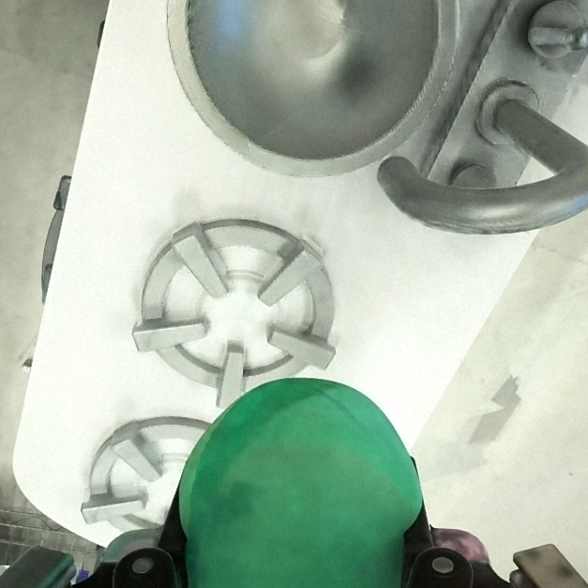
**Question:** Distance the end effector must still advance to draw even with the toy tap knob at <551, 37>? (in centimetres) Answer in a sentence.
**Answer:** The toy tap knob at <551, 37> lies ahead of the gripper tips, along the gripper axis, by 21.9 cm.

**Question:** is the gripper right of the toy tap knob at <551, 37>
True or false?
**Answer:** False.

